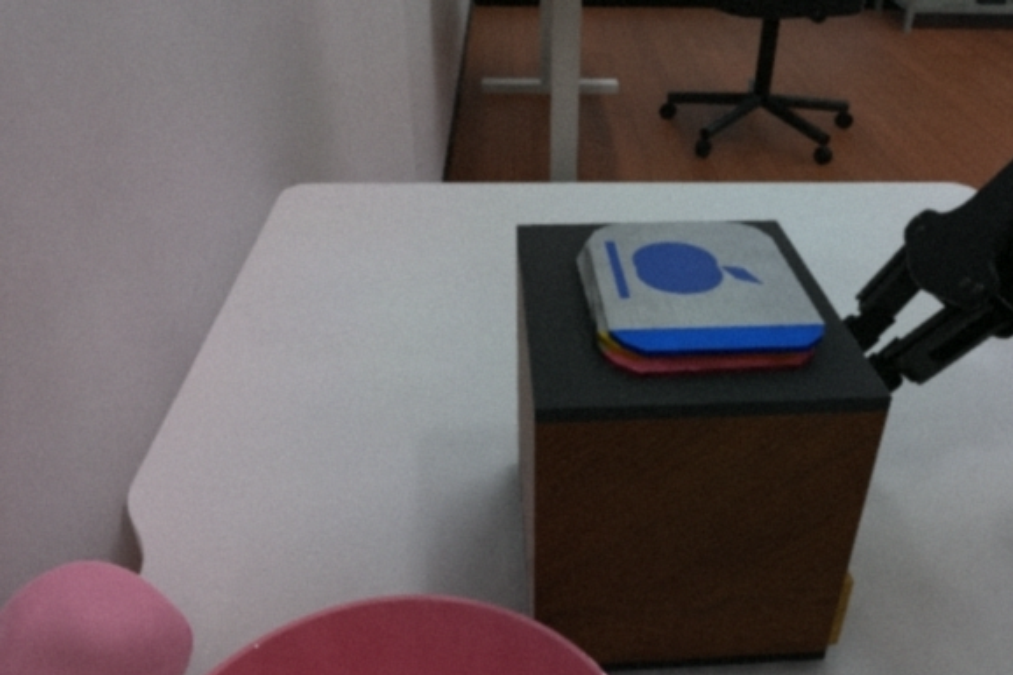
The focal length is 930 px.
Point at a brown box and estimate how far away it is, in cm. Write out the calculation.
Location: (635, 582)
Edge pixels: (519, 448), (879, 443)
Apparent size = sqrt((879 - 519)**2 + (448 - 443)**2) = 360 px
Physical size ~ 12.7 cm
Depth = focal length * physical size / apparent size = 930 * 12.7 / 360 = 32.8 cm
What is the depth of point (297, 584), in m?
0.416
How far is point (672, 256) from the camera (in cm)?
37.5
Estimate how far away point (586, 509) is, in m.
0.327
